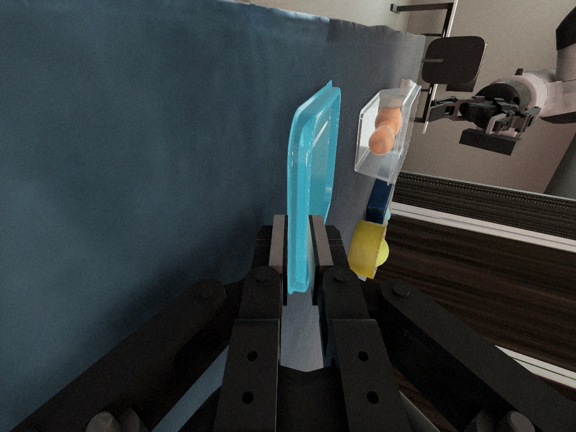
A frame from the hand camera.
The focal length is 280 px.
How far from the camera would you say the yellow tape roll located at (365,254) is (meters)?
I'd say 0.490 metres.

What distance is the clear plastic box located at (396,121) from the camera at (meters)?
It's roughly 0.315 metres from the lens.

Would you say point (349,377) lies more than 0.1 metres from where the camera is?
No

how far away is point (207,405) from the camera in this shot
In meters, please.
0.064 metres.

distance from the yellow tape roll located at (365,254) to the clear plastic box located at (396,121) (meters)?
0.248 metres or so.

What's the range from the camera to point (138,40) (meters)?
Its depth is about 0.081 metres.

Compute the depth of point (567,59) in camera coordinates. In meters, please.
I'd estimate 0.450 metres.

How far is point (448,380) from me, looking through this camera (meters)?
0.075 metres from the camera.

